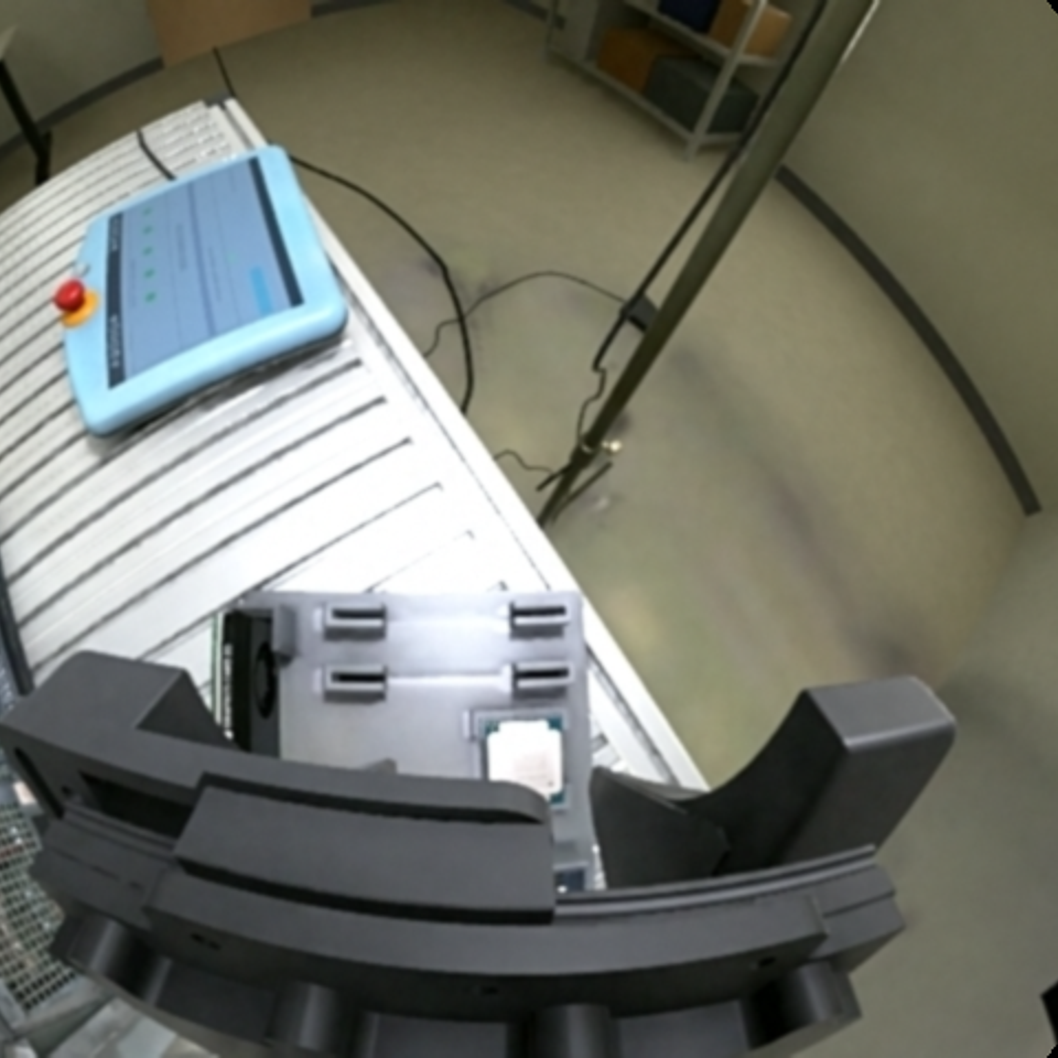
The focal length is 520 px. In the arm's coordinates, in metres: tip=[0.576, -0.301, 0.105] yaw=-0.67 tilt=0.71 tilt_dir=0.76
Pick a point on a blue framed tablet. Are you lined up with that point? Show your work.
Blue framed tablet: pixel (195, 314)
Going straight down, the gripper lands at: (466, 730)
Error right in the picture ≈ -0.214 m
Error up in the picture ≈ 0.262 m
Picture right, in the arm's axes = (cos(yaw), sin(yaw)) = (cos(-0.67), sin(-0.67)) = (0.784, -0.621)
Picture up, in the arm's axes = (-sin(yaw), cos(yaw)) = (0.621, 0.784)
Move = error right * picture right + error up * picture up = -0.214 * (0.784, -0.621) + 0.262 * (0.621, 0.784) = (-0.005, 0.338) m
New position = tip + move = (0.576, -0.301) + (-0.005, 0.338) = (0.571, 0.037) m
Length of the move = sqrt((-0.005)^2 + 0.338^2) = 0.338 m
Lined up (within 0.02 m)? 0.338 >= 0.02, so no
